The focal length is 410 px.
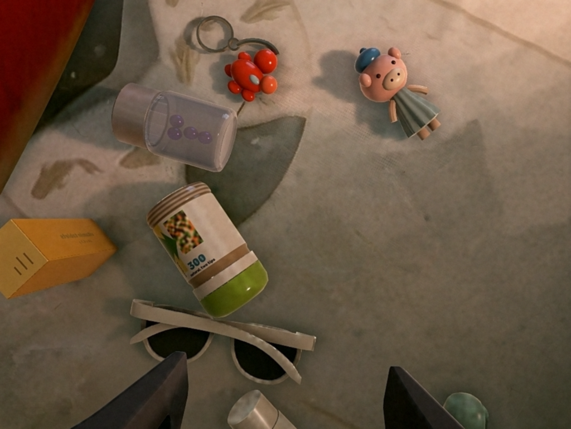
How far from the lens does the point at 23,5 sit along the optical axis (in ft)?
0.75

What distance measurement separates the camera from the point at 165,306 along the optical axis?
269 millimetres

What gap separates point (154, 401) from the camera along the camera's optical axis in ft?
0.27

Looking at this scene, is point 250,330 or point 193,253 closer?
point 193,253

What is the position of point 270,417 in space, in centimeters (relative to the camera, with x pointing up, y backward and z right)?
(-12.4, -24.8, -0.9)

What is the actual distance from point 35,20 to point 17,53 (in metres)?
0.02

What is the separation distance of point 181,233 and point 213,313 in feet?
0.16

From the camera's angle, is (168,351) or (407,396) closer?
(407,396)

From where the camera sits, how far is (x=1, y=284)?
0.653 ft

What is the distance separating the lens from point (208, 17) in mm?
271

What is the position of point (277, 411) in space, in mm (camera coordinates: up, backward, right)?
(-125, -259, -5)

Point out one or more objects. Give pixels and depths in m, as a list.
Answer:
- small yellow carton (66,255): 0.216 m
- white sunglasses (265,349): 0.249 m
- red figure keychain (240,73): 0.260 m
- translucent jar (171,128): 0.236 m
- toothpick jar (202,220): 0.235 m

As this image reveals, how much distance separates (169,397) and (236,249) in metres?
0.15

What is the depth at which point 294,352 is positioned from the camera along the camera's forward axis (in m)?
0.27

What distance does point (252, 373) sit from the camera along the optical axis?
0.888 feet

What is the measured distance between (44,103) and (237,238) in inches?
6.49

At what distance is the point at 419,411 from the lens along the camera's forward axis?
8.0cm

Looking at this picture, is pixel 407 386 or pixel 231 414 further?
pixel 231 414
